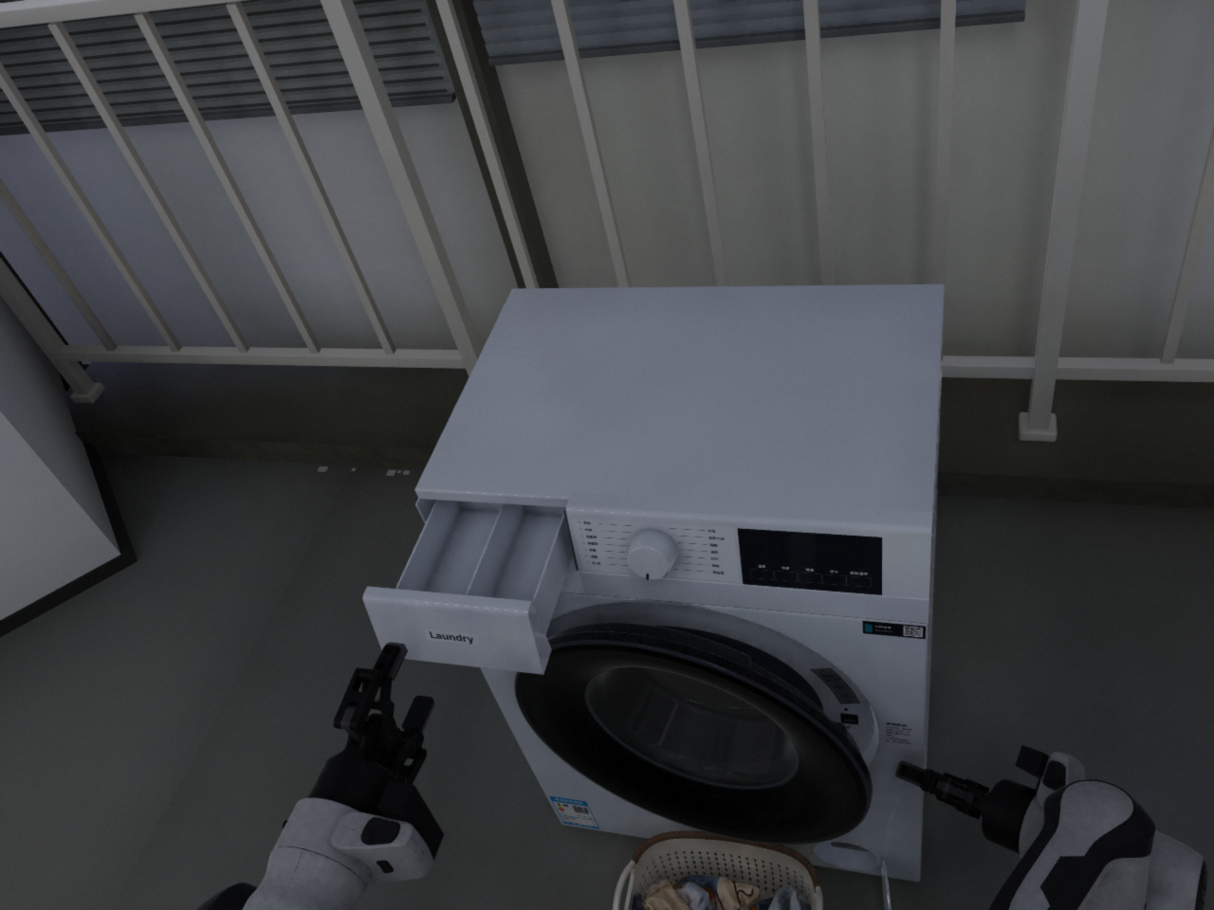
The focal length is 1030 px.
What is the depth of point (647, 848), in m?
1.605
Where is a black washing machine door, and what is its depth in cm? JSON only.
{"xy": [775, 750], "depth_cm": 132.4}
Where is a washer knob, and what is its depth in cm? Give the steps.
Location: (652, 556)
Endpoints: (640, 575), (662, 530)
Apparent size = sqrt((662 - 640)^2 + (575 - 530)^2) = 50 px
Physical size: about 5.7 cm
Distance = focal length * physical size / apparent size = 1030 * 5.7 / 50 = 117.4 cm
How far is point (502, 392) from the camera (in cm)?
133.3
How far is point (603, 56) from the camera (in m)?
1.927
